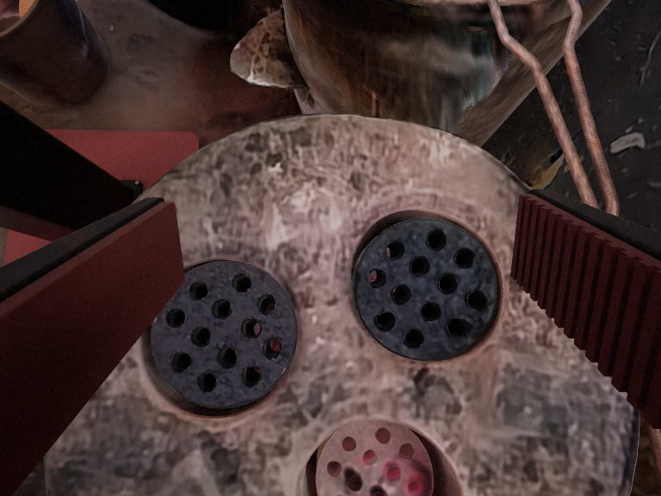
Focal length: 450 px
In the image from the wrist camera, what shift lines the gripper up on the black briquette located at <460, 288>? -> 8.5cm to the right and 9.6cm down
How do I get my jaws over to the surface at <389, 83>? Need all three directions. -> 5.1cm to the right, 4.3cm up and 36.9cm forward
Align with the surface at <329, 40>: left or right? -> Left
Up-down offset from the TCP line to the surface at <329, 40>, per the wrist camera? -> 8.3cm up
Are the gripper fingertips closer than 10cm to the surface at <331, 160>? Yes or no? -> No
Work out how far the black briquette located at <460, 288> is from the camera's viewpoint. -> 31.9cm
